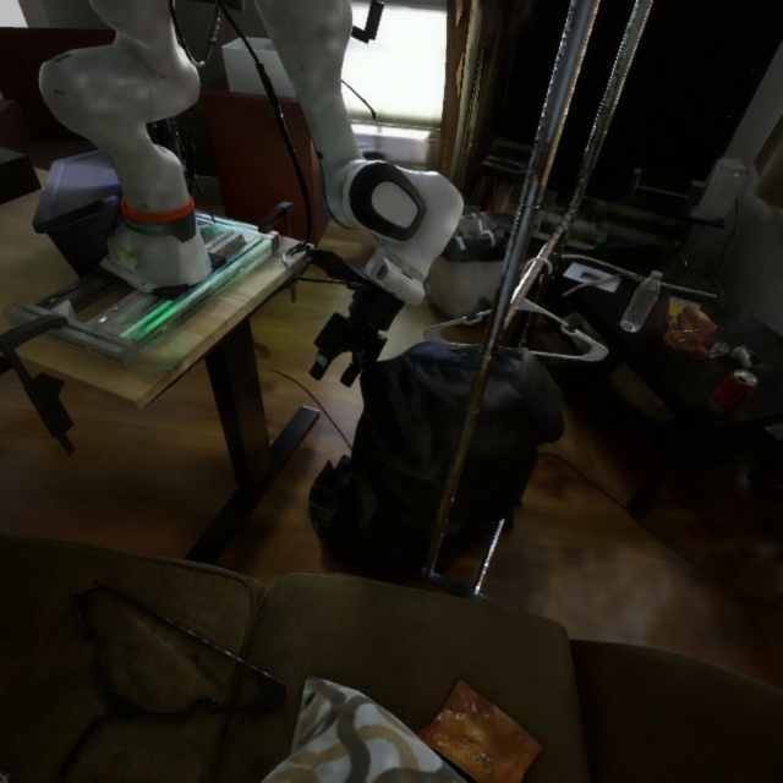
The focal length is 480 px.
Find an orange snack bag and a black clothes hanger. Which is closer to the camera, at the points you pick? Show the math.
Orange snack bag: at (682, 329), depth ~ 144.7 cm
Black clothes hanger: at (268, 691), depth ~ 74.3 cm
Comparison: 74.3 < 144.7
Answer: black clothes hanger
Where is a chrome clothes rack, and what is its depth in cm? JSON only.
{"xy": [513, 262], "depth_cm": 62.0}
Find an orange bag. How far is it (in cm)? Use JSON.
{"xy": [467, 740], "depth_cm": 68.9}
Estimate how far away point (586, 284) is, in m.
1.694
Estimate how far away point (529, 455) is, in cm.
109.6
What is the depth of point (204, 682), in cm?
75.2
